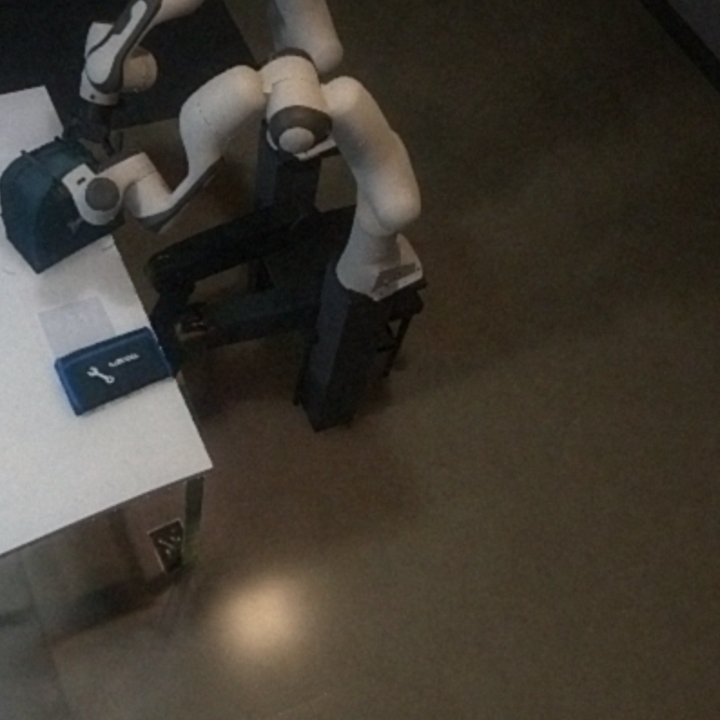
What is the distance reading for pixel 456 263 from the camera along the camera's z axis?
10.514ft

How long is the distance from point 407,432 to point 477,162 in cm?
133.0

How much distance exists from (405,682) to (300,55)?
5.614ft

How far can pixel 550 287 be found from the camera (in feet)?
10.560

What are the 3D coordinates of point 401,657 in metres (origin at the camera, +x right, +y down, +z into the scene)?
(0.124, 0.878, 2.383)

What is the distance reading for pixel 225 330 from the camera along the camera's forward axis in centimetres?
226.1

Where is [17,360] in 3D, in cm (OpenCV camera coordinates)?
(-80.0, -0.1, 186.1)

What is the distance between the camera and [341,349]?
2290 millimetres

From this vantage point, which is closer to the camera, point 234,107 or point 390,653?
point 234,107

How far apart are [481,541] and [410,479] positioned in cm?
29.7

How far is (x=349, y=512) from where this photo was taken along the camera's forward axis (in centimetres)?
259.5

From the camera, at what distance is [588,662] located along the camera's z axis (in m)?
2.473

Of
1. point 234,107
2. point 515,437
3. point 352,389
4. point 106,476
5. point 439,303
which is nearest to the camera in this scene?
point 234,107

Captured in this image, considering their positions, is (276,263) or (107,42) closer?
(107,42)

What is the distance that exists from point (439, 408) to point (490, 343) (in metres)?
0.352

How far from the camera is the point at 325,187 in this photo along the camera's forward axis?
3.302m

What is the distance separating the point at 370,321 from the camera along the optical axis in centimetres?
222.9

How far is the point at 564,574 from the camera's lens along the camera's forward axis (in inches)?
102.79

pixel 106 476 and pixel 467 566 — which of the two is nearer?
pixel 106 476

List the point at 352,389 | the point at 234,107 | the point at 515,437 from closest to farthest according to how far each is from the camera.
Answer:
the point at 234,107 < the point at 352,389 < the point at 515,437

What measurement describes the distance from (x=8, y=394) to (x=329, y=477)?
1133 mm

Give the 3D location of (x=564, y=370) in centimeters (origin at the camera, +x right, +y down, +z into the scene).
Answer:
(73.7, 4.3, 302.5)

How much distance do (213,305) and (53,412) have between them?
0.597 m
